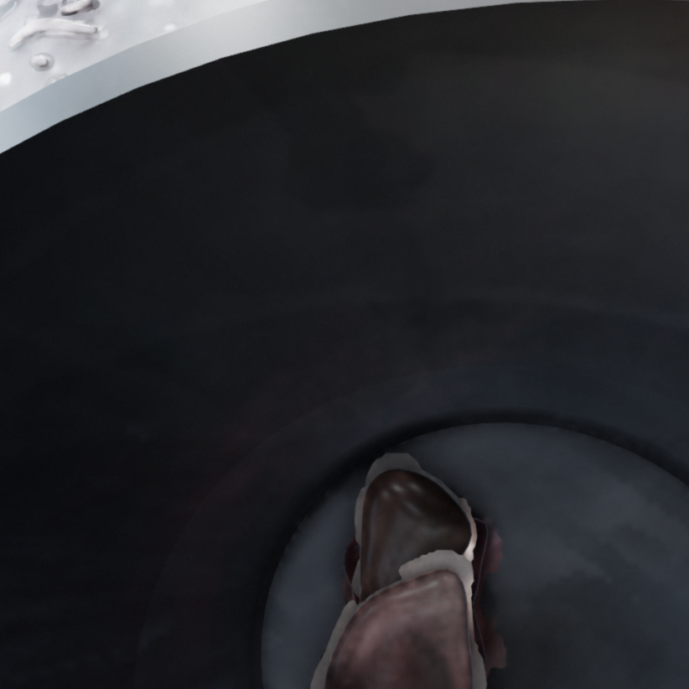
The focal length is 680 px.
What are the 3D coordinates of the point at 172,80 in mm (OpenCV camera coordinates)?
(-23, -36, 89)

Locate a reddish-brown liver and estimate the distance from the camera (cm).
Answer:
(401, 686), 22.7 cm

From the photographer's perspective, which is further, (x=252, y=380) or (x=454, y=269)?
(x=252, y=380)

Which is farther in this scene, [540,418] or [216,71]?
[540,418]

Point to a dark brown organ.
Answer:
(395, 536)

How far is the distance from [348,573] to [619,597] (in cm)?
9.9

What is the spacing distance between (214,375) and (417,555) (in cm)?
11.7

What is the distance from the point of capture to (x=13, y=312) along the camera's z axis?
0.121 metres

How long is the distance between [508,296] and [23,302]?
0.342 feet

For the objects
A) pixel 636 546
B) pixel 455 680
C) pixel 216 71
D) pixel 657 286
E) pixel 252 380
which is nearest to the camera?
pixel 216 71

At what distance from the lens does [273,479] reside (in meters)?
0.256

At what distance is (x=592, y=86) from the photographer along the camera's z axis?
90 mm

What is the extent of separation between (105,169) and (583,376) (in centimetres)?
15.9

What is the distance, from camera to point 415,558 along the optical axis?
248 millimetres

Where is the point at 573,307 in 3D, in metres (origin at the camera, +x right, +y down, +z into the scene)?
(0.052, -0.009, 0.161)

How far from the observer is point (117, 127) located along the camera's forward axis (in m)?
0.095

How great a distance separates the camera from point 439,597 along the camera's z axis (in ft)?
0.770

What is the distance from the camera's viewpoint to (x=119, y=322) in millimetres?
138

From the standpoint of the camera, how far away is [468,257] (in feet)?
0.469
